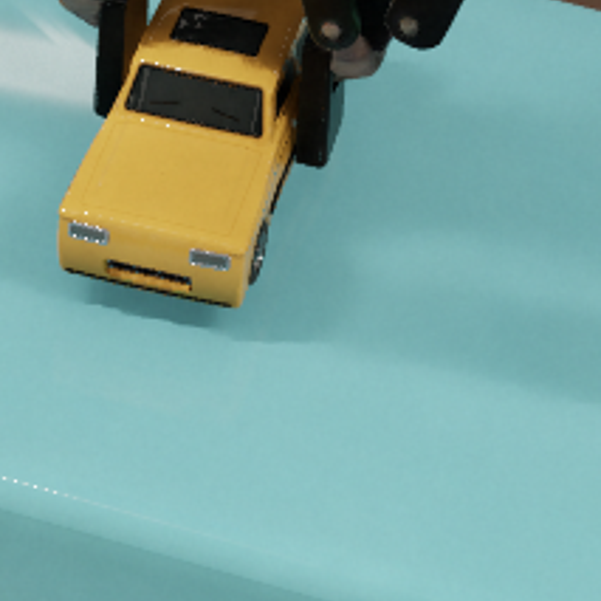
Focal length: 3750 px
Is the spot at pixel column 371, row 407 more distant from the camera than 200 centimetres?
Answer: no
What's the distance from my viewpoint to the spot at pixel column 458, row 554? Write numbers in words.
Answer: eighty-four centimetres
Work out how far the yellow toy car at column 167, row 187 is from the camera's viewpoint. Write numbers in words.
Answer: eighty-eight centimetres
Is the separation between the spot at pixel column 320, row 334 and the camera under 61 centimetres?
Answer: no
Distance of the yellow toy car at column 167, row 187 relative to the spot at pixel column 371, row 407? Write numbers in words.
Answer: seven centimetres
depth of the spot at pixel column 69, row 444
Write numbers in words.
Answer: eighty-five centimetres
Checking: how far is the spot at pixel column 455, row 60 from my camera right now? Write numbers in words.
Answer: ninety-seven centimetres
Camera distance of the spot at pixel column 108, row 551? Write numbers in words.
Answer: eighty-five centimetres
